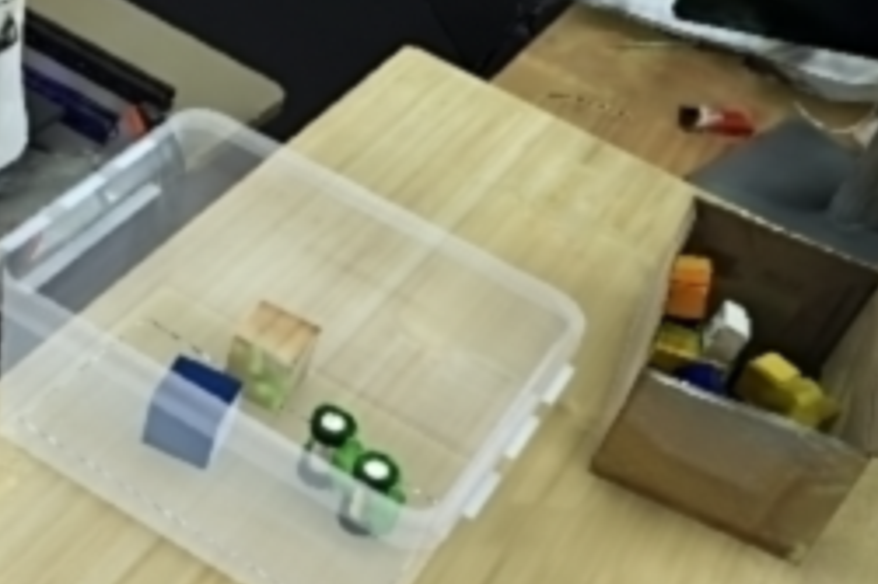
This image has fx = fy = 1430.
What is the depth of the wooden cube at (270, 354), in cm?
100.4
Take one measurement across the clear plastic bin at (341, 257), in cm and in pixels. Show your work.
True span ≈ 32.1 cm
Edges: (38, 213), (489, 492)
Span in the image = √((489 - 38)² + (492 - 213)²) = 530 px
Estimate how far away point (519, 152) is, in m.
1.319
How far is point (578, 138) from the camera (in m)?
1.358
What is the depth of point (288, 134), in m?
2.714
